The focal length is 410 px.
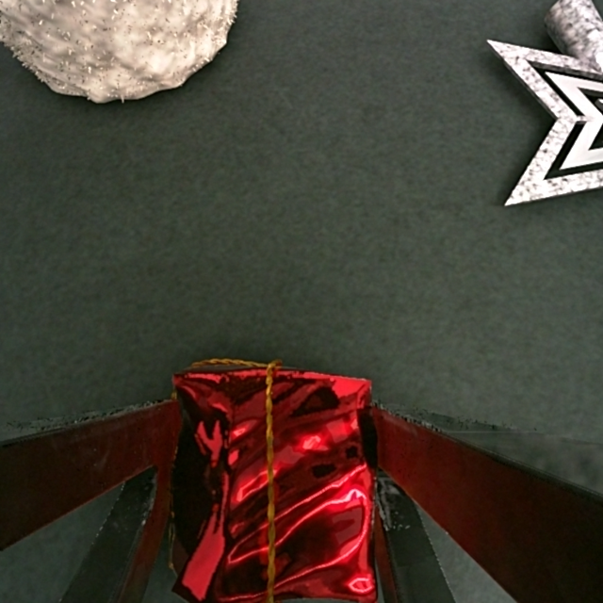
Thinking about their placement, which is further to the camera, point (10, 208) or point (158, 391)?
point (10, 208)

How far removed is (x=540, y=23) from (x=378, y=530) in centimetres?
17.0

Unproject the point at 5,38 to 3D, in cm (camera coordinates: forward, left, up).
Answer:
(11.6, 8.5, 7.6)

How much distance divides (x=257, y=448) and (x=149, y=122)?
0.384ft

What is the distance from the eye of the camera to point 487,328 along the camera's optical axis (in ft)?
0.348

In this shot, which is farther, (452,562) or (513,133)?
(513,133)

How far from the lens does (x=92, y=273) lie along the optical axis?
4.56 inches

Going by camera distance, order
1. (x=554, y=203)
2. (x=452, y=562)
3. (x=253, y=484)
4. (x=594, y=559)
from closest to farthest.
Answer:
(x=594, y=559) < (x=253, y=484) < (x=452, y=562) < (x=554, y=203)

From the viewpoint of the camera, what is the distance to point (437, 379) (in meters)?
0.102

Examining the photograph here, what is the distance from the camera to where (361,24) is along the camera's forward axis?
5.72 inches

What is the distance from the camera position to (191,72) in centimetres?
13.6

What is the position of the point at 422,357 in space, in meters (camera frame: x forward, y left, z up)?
(0.104, -0.031, -0.014)

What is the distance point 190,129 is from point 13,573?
5.01 inches

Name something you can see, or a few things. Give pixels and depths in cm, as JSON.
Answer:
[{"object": "red gift box ornament", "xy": [287, 470], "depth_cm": 6.3}, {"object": "silver star ornament", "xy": [585, 45], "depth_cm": 12.5}]

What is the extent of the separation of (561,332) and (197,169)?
4.46 inches

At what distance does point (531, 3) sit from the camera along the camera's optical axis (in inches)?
5.73

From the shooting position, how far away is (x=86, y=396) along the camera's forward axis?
104 mm

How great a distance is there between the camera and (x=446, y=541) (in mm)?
90
